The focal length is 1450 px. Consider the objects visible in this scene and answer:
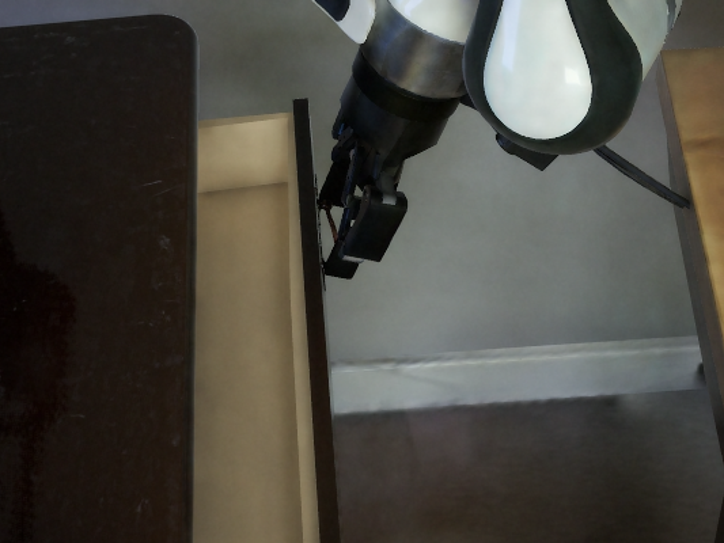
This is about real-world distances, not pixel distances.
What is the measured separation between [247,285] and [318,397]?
192 millimetres

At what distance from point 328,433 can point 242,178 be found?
320mm

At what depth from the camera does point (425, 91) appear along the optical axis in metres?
0.929

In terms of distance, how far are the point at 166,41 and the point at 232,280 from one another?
18.9cm

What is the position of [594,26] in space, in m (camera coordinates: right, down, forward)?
(0.124, -0.131, 0.773)

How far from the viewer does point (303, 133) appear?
1.088m

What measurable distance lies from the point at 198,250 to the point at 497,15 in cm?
39.9

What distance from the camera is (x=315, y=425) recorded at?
0.898 meters

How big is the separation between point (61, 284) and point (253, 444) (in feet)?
0.554

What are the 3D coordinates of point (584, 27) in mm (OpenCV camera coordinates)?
(119, -130, 772)

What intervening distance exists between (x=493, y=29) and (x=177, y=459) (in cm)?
30.1

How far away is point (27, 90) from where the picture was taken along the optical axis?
3.510ft

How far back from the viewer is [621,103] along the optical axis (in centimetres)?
79.5

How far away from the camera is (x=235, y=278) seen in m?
1.090

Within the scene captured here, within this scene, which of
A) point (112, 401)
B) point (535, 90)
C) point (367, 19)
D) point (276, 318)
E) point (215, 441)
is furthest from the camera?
point (276, 318)

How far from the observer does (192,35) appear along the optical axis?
1105 millimetres

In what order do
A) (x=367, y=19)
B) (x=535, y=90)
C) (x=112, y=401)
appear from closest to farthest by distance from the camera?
1. (x=535, y=90)
2. (x=112, y=401)
3. (x=367, y=19)

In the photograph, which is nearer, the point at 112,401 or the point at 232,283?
the point at 112,401

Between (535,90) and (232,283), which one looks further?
(232,283)

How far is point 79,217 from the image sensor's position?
0.973 meters

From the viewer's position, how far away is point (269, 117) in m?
1.114

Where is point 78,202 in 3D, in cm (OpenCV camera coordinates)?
(-19.2, -4.6, 98.3)

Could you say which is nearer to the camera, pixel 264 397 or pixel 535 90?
pixel 535 90
